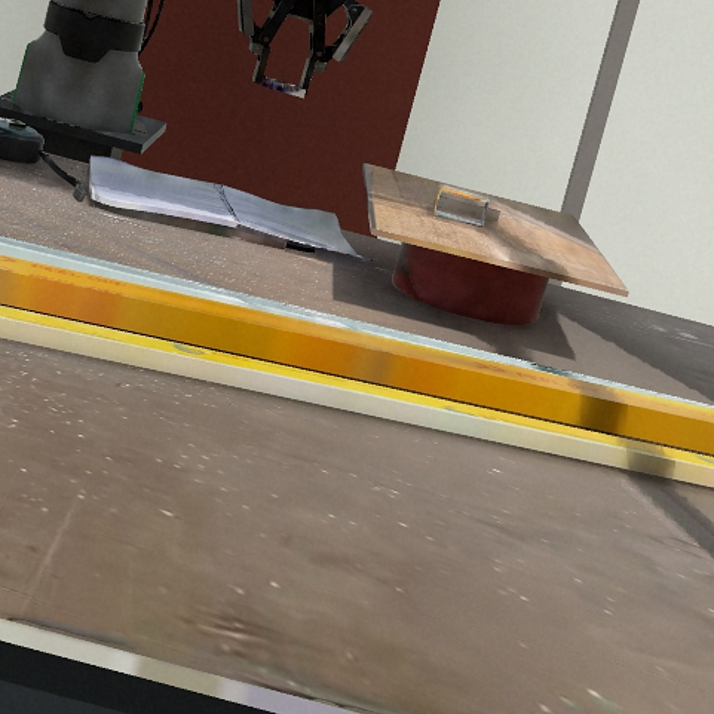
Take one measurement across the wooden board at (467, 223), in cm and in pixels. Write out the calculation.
Actual size ≈ 23.7 cm
Edges: (366, 198), (603, 257)
Size in the image = √((603 - 366)² + (257 - 198)²) = 244 px
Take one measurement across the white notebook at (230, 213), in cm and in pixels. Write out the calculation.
Actual size ≈ 29.0 cm
Edges: (87, 180), (345, 240)
Size in the image = √((345 - 87)² + (240 - 180)²) = 265 px
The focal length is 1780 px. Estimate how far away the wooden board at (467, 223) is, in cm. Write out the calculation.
Distance from the camera = focal length × actual size / size in the image = 1780 × 23.7 / 244 = 172.9 cm
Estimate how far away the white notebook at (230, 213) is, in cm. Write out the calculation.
Distance from the camera = focal length × actual size / size in the image = 1780 × 29.0 / 265 = 194.8 cm
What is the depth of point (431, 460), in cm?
121.9
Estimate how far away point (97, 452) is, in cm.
105.6
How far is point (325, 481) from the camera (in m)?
1.113
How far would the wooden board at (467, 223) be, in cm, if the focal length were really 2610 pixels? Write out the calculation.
Distance from the camera = focal length × actual size / size in the image = 2610 × 23.7 / 244 = 253.5 cm
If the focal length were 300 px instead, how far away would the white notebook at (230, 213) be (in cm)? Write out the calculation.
Distance from the camera = focal length × actual size / size in the image = 300 × 29.0 / 265 = 32.8 cm
